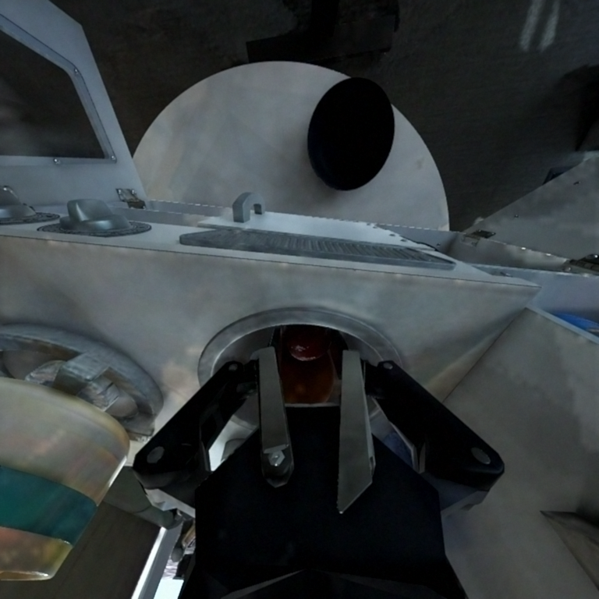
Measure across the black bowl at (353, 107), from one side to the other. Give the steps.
Actual size ≈ 17.4 cm
Edges: (307, 134), (394, 134)
Size in pixels = 394 − 307 = 87 px
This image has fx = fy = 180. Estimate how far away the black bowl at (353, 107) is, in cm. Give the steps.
Distance from the camera = focal length × actual size ÷ size in pixels = 180 × 17.4 ÷ 87 = 36.0 cm
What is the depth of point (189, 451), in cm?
6.9
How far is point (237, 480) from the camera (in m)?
0.063
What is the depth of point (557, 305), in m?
0.207
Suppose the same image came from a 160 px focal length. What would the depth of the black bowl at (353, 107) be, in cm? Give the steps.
Distance from the camera = focal length × actual size ÷ size in pixels = 160 × 17.4 ÷ 87 = 32.0 cm
